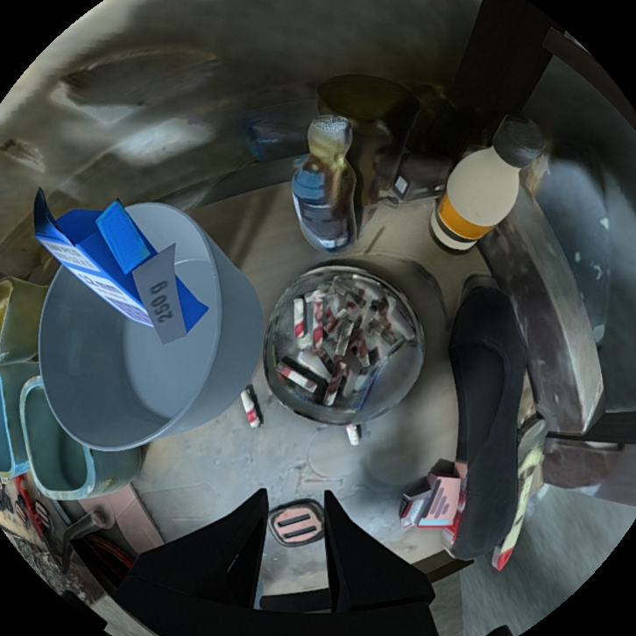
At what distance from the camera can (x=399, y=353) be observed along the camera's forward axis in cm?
18.9

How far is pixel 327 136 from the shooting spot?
110 millimetres

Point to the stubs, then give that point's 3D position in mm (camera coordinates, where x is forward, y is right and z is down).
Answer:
(317, 338), at (183, 0, 14)

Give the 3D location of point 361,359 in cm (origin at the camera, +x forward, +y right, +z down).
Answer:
(17.9, 3.0, 2.9)

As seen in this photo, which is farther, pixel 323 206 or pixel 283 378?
pixel 283 378

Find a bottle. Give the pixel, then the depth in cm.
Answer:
(332,227), 17.8 cm

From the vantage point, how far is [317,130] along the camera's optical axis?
10.9 cm

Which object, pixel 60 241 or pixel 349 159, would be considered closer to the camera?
pixel 60 241

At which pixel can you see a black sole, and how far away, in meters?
(482, 444), 0.160 meters

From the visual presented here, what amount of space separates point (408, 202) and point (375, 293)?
10.9cm

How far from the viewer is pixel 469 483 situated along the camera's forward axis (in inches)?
5.91

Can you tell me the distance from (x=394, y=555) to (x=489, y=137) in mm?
321

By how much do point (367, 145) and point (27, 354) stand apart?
403 mm

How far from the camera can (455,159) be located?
22.6 centimetres

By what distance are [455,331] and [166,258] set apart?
8.16 inches

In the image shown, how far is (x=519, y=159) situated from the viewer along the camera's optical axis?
9.1 centimetres

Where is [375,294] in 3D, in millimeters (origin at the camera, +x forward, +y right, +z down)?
(201, 45, -18)

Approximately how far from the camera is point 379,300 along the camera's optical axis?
20.0 cm

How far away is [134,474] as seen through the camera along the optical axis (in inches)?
6.18
